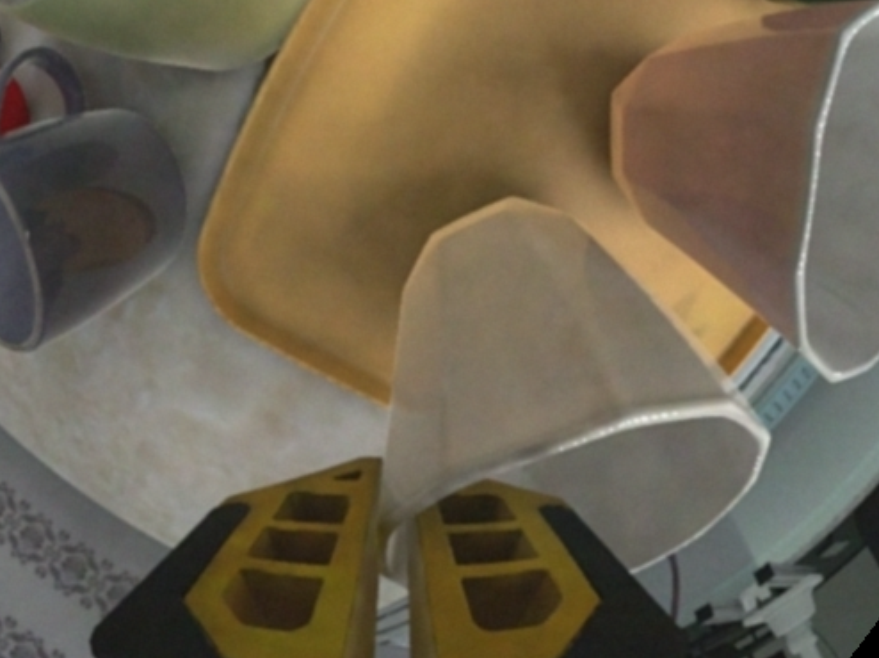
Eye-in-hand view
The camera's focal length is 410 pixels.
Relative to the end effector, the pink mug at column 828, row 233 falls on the right.
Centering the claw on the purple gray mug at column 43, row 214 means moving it 106 mm left and 59 mm up.
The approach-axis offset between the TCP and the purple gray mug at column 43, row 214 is 24 mm.
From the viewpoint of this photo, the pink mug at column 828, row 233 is 78 mm away.
